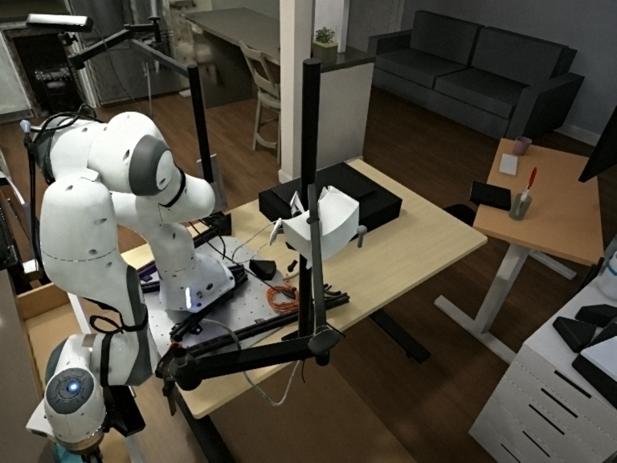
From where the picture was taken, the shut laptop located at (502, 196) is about 1.86 m away.
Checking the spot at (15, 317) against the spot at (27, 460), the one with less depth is the spot at (27, 460).
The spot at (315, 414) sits 1.81 m from the camera.
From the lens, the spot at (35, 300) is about 1.24 m away.
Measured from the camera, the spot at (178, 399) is 1.74 m away.
